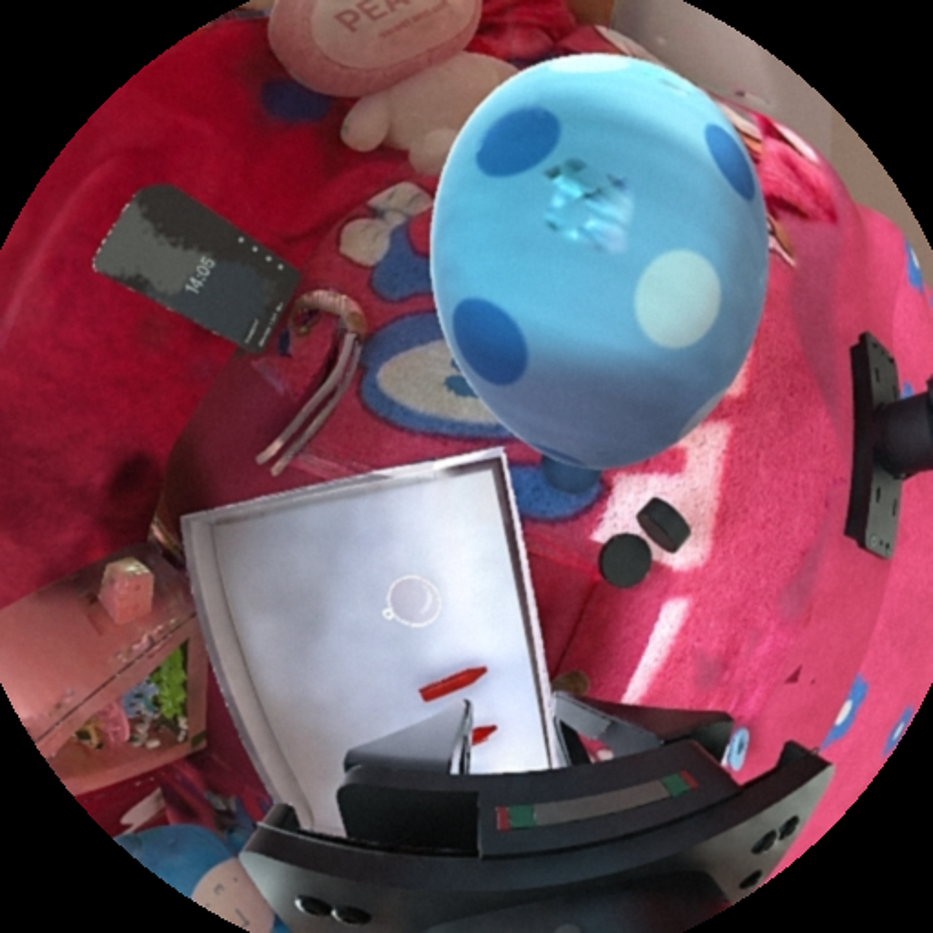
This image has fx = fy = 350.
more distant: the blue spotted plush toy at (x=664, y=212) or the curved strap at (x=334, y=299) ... The curved strap.
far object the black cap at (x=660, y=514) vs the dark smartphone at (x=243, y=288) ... The dark smartphone.
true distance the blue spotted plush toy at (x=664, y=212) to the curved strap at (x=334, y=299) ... 21 cm.
